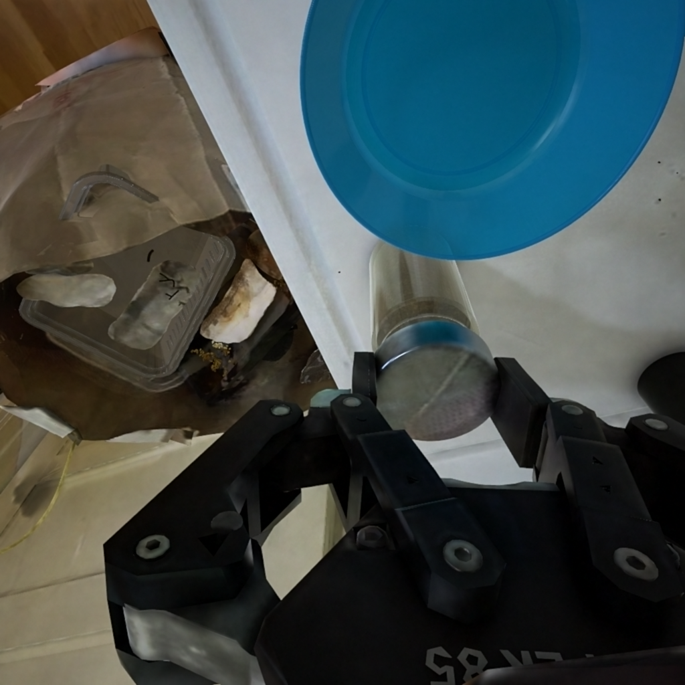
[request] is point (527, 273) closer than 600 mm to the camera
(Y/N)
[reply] Y
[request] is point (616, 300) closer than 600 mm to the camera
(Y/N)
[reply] Y
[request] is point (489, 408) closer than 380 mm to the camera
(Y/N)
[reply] Y
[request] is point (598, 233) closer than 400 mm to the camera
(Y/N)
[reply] Y
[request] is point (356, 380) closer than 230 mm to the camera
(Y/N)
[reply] Y
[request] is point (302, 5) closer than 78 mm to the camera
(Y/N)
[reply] N
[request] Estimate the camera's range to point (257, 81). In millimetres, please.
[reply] 194 mm
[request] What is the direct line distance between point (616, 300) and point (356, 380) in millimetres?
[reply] 184 mm
